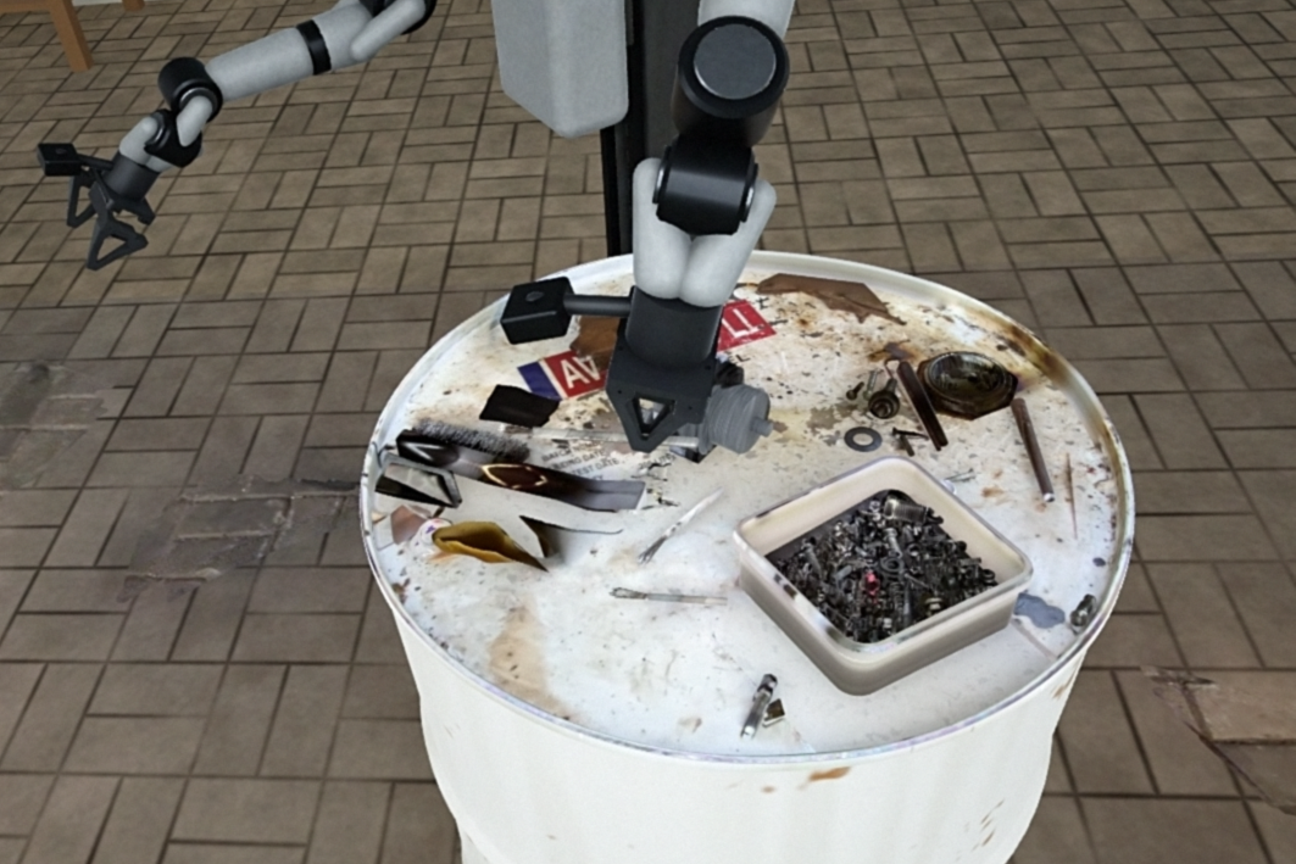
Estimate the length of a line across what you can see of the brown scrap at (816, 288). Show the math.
True size ≈ 11.5 cm
Edges: (769, 276), (887, 308)
Size in the image = sqrt((887 - 769)^2 + (308 - 276)^2) = 122 px
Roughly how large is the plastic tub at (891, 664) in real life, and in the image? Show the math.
True size ≈ 15.7 cm
Edges: (773, 622), (984, 519)
Size in the image = sqrt((984 - 773)^2 + (622 - 519)^2) = 235 px
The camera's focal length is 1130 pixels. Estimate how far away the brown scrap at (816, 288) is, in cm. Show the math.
Distance from the camera = focal length * true size / size in the image = 1130 * 11.5 / 122 = 106.5 cm
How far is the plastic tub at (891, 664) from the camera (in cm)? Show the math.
Distance from the camera = focal length * true size / size in the image = 1130 * 15.7 / 235 = 75.5 cm
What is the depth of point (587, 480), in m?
0.879
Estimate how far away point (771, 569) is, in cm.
74.4
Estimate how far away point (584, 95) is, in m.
1.234
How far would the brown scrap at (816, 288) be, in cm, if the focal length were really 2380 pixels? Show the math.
Distance from the camera = focal length * true size / size in the image = 2380 * 11.5 / 122 = 224.3 cm
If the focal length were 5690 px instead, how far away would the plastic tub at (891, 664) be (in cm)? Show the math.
Distance from the camera = focal length * true size / size in the image = 5690 * 15.7 / 235 = 380.1 cm
